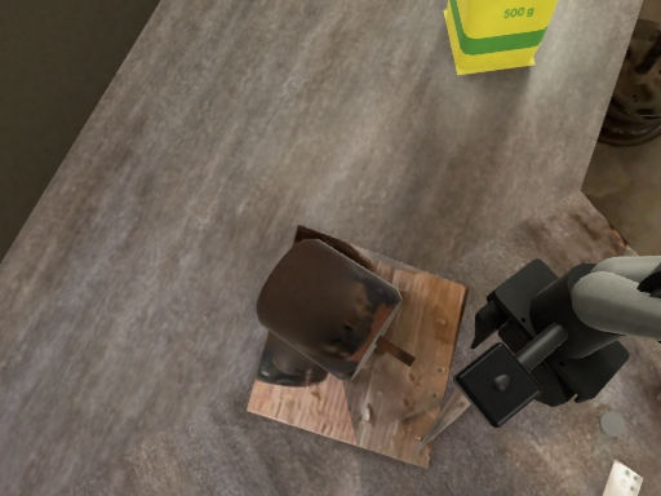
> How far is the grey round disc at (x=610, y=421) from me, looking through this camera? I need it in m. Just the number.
0.464
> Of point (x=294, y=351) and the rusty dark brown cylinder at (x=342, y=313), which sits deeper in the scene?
point (x=294, y=351)
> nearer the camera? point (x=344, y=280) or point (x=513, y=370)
point (x=513, y=370)
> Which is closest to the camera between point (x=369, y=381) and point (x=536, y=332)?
point (x=536, y=332)
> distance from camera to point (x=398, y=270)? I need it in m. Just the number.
0.524
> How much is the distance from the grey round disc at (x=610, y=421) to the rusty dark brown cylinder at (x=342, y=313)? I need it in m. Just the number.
0.281
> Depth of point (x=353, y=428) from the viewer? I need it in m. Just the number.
0.481
